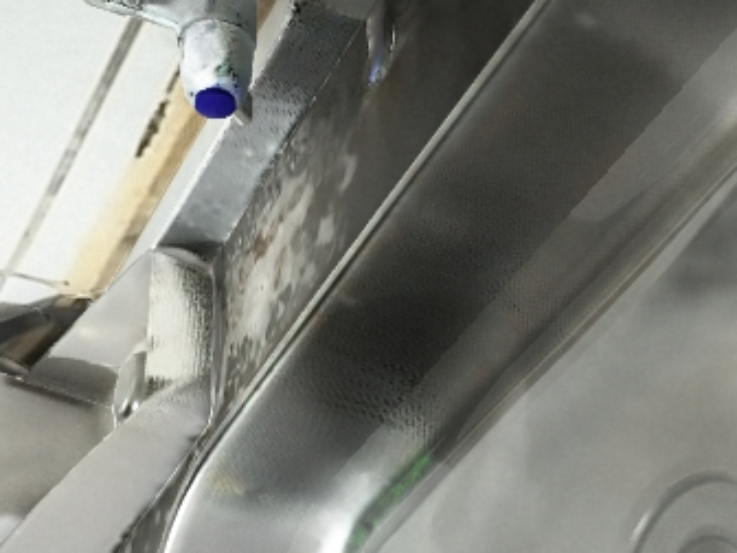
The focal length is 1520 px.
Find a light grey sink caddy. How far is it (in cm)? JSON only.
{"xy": [137, 457], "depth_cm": 69.8}
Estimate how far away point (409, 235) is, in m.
0.575
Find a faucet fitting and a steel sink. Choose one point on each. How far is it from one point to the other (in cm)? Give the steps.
Faucet fitting: at (205, 62), depth ≈ 53.2 cm
Steel sink: at (439, 231), depth ≈ 57.3 cm
Offset across the image ≈ 9.5 cm
Depth offset = 57.3 − 53.2 = 4.1 cm
Straight-line distance = √(offset across the image² + depth offset²) = √(9.5² + 4.1²) = 10.3 cm
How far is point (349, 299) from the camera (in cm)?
60.2
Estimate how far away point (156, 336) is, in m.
0.686
